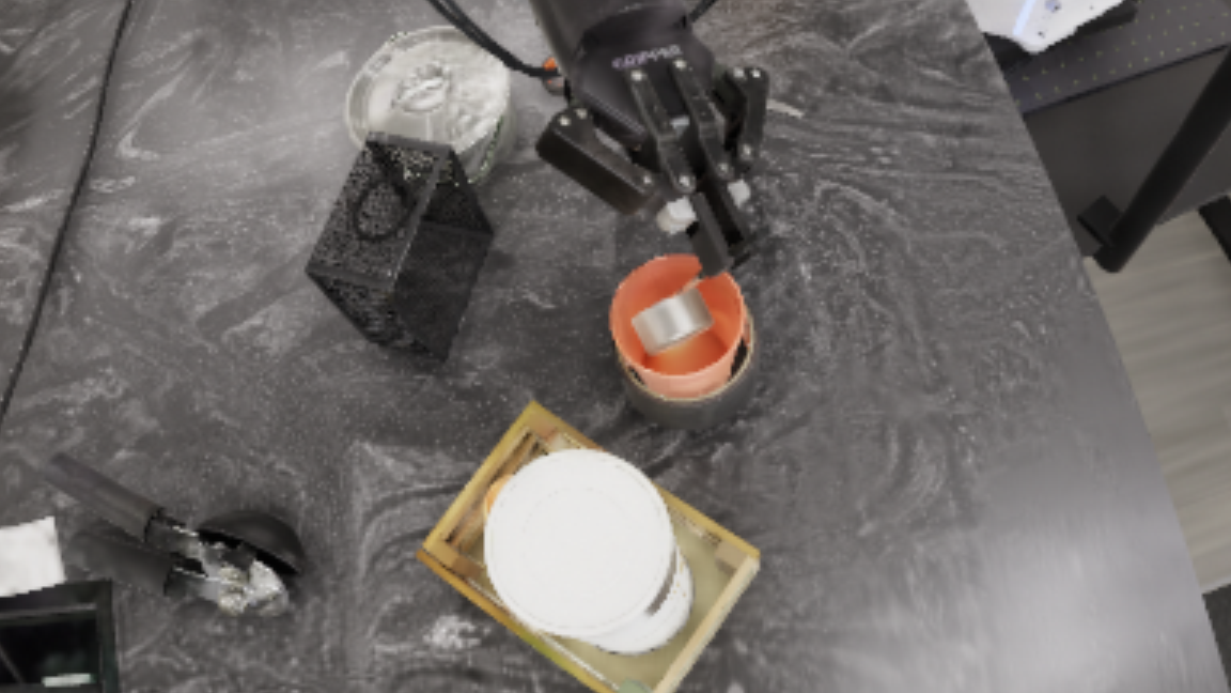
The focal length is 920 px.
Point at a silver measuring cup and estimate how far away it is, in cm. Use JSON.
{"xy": [665, 322], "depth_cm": 49.8}
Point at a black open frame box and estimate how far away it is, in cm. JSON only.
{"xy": [318, 277], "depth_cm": 49.6}
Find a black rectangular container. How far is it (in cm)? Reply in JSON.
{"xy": [56, 672], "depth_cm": 51.4}
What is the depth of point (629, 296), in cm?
53.4
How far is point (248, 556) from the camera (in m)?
0.496
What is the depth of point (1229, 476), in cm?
152.8
